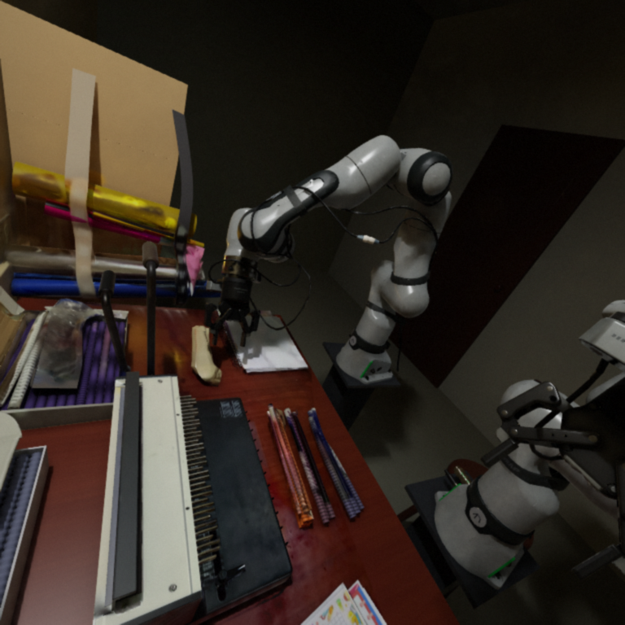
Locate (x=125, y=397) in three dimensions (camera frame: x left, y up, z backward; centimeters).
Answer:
(30.4, -13.8, -47.4)

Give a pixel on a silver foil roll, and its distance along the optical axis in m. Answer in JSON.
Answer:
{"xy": [40, 265], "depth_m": 0.833}

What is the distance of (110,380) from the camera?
630 mm

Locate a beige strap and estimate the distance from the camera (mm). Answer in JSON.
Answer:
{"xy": [76, 176], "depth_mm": 759}

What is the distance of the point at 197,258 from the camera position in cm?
101.8

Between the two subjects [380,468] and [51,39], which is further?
[380,468]

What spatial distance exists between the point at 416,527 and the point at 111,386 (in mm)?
800

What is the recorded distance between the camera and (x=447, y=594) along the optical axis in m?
1.09

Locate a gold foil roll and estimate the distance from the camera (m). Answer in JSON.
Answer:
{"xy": [161, 226], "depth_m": 0.955}

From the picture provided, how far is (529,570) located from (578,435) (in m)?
0.65

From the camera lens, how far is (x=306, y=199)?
63.2 centimetres

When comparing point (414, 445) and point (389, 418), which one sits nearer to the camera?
point (414, 445)

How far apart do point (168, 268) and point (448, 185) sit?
0.90 m

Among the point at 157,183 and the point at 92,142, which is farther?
the point at 157,183

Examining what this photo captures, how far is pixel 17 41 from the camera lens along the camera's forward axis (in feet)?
2.27

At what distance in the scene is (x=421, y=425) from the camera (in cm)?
205.4

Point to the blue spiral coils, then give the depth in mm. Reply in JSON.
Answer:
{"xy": [330, 457], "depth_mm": 679}

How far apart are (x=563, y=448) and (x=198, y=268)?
1035 mm

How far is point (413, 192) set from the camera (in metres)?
0.68

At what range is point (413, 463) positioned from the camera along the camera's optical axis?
1.74m

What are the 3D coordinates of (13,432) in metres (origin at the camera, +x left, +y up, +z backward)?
(0.436, -0.175, -0.426)

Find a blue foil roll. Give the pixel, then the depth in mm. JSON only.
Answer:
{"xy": [20, 285], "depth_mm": 823}

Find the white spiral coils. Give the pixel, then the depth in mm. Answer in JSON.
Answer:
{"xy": [30, 362], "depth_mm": 574}
